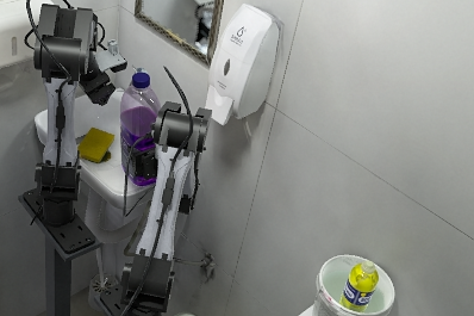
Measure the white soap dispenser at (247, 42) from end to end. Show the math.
Physical size ≈ 20.4 cm
Edges: (233, 99), (257, 8)
Size in the image = √((257 - 233)² + (99 - 8)²) = 94 px
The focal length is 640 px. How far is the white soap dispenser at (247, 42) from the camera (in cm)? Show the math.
Depth = focal length · physical size / size in the image = 640 · 20.4 / 94 = 138.9 cm
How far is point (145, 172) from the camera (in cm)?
147.4
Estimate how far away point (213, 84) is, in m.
1.446
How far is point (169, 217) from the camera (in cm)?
112.1
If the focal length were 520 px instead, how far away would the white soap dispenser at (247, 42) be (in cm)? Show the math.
Depth = focal length · physical size / size in the image = 520 · 20.4 / 94 = 112.9 cm
